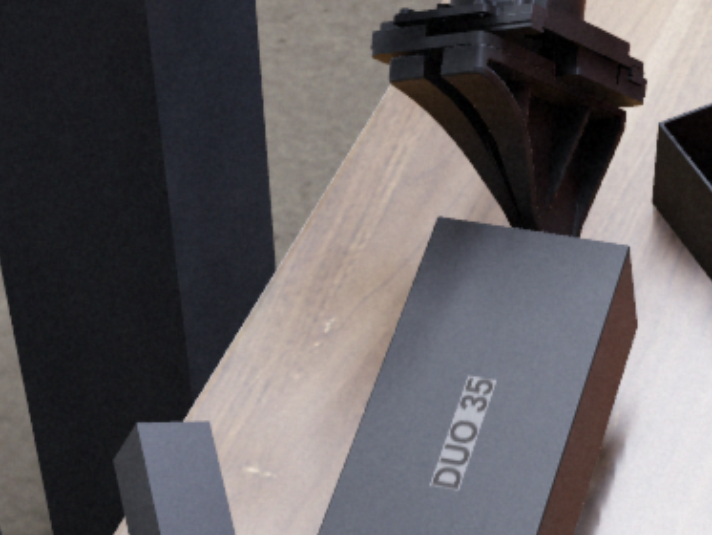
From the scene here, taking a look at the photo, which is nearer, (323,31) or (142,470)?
(142,470)

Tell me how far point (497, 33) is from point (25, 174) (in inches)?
28.40

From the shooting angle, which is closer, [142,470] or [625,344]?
[142,470]

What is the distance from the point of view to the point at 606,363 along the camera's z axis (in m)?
1.044

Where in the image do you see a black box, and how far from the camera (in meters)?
(443, 497), 0.990 meters

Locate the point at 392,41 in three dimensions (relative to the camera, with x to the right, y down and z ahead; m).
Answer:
(0.015, -0.093, 1.062)

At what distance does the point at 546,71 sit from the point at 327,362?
172 millimetres

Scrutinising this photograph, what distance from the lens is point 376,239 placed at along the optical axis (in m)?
1.187

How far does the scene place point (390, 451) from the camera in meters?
1.007

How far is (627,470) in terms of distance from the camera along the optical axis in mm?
1096

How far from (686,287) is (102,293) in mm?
683

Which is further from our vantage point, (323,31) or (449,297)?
(323,31)

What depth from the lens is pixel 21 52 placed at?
1.613 metres

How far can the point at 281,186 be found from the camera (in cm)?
240.2

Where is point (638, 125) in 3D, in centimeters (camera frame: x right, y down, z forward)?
(13.4, -6.8, 123.1)

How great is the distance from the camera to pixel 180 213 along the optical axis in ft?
5.534

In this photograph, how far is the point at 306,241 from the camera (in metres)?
1.187

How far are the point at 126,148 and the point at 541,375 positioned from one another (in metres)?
0.667
